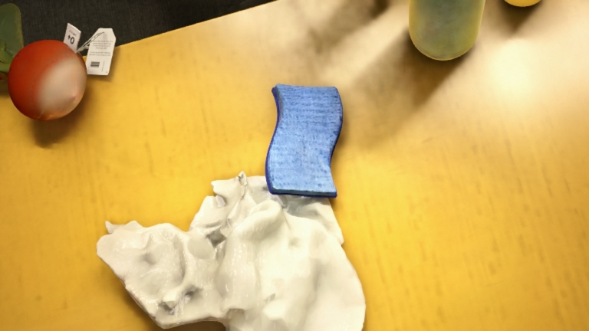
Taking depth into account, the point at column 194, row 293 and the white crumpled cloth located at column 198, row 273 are 2.0 cm apart.
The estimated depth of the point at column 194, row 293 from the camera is 72.0 cm.
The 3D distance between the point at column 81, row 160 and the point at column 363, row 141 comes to 29.0 cm.
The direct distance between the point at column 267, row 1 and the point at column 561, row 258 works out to 97.4 cm.
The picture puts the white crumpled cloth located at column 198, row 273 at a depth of 71.8 cm.
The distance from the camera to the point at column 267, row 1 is 156.4 cm.
